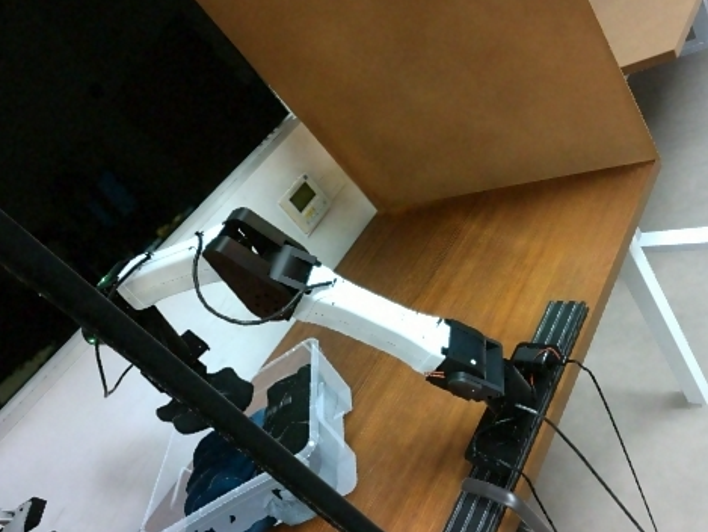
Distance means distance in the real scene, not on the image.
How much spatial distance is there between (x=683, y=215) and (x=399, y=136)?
3.933ft

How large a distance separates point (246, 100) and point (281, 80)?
11.9 centimetres

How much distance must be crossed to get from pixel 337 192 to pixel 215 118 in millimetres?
395

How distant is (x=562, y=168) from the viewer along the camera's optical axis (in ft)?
3.476

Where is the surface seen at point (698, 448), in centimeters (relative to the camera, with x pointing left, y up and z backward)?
(-85.0, -44.9, -122.6)

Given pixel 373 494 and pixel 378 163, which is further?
pixel 378 163

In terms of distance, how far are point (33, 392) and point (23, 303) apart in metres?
0.186

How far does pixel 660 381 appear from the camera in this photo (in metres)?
1.401

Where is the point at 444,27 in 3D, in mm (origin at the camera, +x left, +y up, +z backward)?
(-172, 451, -944)

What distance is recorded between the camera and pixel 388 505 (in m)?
0.743

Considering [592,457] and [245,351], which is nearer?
[245,351]

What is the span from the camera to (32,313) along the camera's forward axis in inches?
40.94

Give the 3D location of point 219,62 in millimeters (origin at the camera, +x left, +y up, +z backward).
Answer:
(356, 537, -1314)

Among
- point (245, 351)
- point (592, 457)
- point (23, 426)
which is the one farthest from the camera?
point (592, 457)

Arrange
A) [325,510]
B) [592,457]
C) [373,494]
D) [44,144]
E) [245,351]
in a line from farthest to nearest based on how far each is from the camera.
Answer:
[592,457] > [245,351] > [44,144] > [373,494] > [325,510]

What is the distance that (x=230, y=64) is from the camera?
1.332 metres

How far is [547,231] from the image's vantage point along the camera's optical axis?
972mm

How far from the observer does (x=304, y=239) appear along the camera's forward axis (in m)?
1.395

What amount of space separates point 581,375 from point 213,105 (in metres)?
1.358

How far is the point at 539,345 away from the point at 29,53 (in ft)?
3.811

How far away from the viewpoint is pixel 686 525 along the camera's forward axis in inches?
44.49

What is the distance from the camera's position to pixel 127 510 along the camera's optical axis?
109.2 centimetres

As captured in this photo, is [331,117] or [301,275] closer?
[301,275]
